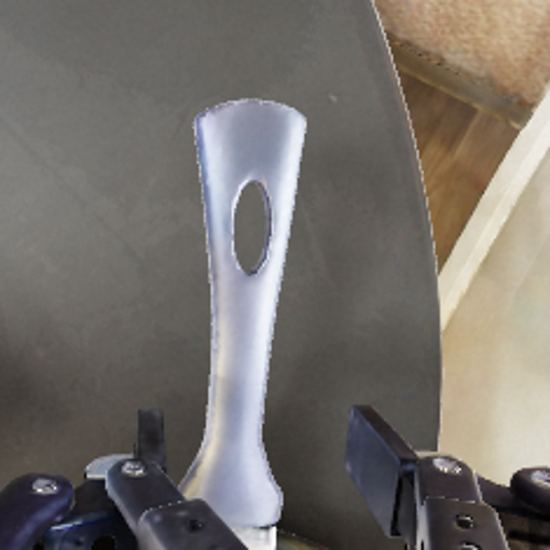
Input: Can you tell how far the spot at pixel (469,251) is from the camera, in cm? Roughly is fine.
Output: about 107 centimeters
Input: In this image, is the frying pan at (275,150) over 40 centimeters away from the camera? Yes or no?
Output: no
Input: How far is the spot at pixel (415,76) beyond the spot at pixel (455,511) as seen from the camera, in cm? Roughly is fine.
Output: about 97 centimeters
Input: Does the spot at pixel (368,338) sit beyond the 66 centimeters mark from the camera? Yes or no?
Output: no
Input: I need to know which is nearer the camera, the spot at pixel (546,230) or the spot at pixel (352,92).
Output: the spot at pixel (352,92)
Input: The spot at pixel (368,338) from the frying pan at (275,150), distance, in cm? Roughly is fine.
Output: about 15 centimeters
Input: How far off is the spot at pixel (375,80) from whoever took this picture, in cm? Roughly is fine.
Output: about 28 centimeters
